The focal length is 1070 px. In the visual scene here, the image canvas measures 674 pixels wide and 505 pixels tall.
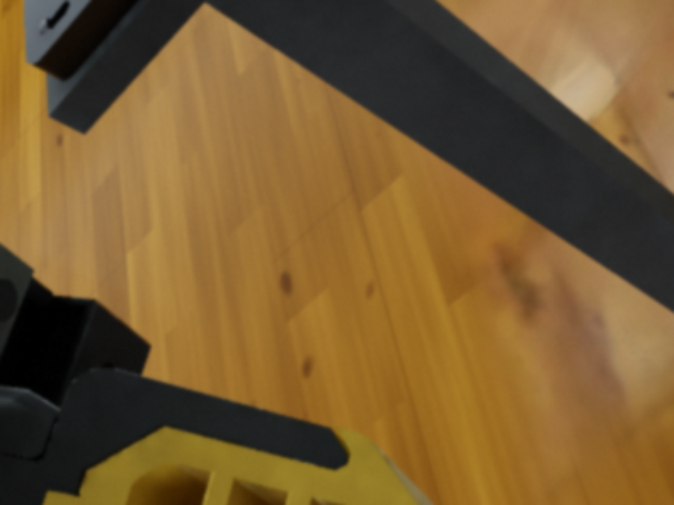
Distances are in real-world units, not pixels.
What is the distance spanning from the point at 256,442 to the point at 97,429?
21mm

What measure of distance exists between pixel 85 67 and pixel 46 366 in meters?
0.154

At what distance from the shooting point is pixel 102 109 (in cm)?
32.7

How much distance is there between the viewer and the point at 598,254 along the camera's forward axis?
1.819ft

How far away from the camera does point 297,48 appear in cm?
42.7

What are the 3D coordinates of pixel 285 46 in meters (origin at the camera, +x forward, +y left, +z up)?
(0.426, 0.019, 0.079)

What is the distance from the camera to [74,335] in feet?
0.606

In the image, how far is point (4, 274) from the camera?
6.79 inches

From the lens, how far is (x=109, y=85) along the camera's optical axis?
321 mm

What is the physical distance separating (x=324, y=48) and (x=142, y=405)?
0.299 m

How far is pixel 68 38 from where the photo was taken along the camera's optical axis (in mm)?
314

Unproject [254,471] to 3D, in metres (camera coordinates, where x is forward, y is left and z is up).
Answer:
(0.145, 0.011, -0.030)

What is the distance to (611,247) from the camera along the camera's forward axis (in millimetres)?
552

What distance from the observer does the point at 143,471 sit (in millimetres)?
145

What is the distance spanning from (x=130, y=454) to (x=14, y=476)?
0.015 meters

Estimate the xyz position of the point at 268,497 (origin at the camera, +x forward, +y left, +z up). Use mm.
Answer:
(150, 10, -35)
